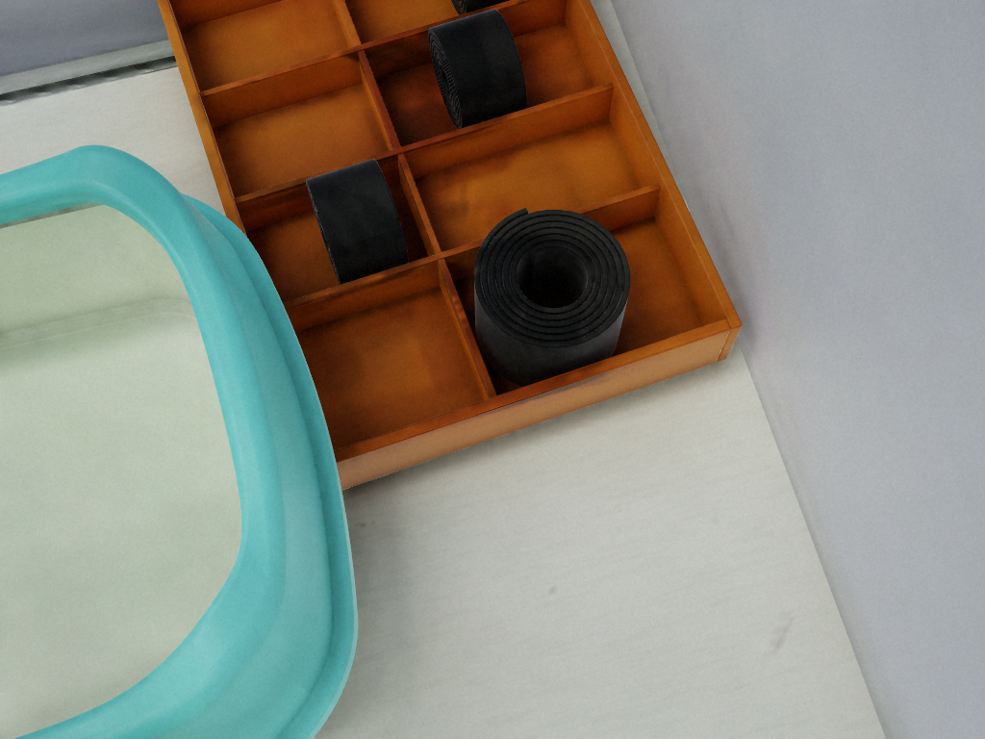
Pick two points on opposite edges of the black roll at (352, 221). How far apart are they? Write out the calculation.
True size: about 4.7 cm
Opposite edges: (321, 232), (396, 208)
Apparent size = sqrt((396 - 321)^2 + (232 - 208)^2) = 79 px
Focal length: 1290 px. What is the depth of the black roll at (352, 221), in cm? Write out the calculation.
Depth = focal length * true size / apparent size = 1290 * 4.7 / 79 = 76.7 cm
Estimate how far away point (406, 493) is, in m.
0.734
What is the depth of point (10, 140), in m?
0.819
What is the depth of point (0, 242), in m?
0.698
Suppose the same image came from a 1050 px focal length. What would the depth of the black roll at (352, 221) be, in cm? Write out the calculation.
Depth = focal length * true size / apparent size = 1050 * 4.7 / 79 = 62.5 cm
